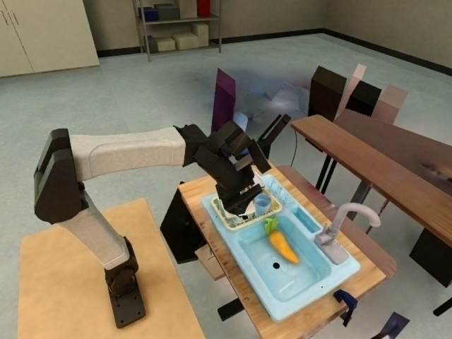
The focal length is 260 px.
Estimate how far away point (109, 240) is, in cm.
53.4
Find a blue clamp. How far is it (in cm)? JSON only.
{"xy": [339, 294], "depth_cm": 64.3}
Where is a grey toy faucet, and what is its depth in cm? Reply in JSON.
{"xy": [334, 249], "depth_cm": 66.2}
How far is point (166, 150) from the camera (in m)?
0.47
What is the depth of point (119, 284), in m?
0.61
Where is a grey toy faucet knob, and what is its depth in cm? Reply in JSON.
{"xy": [323, 238], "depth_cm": 64.1}
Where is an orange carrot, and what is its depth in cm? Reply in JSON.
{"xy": [280, 246], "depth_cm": 70.7}
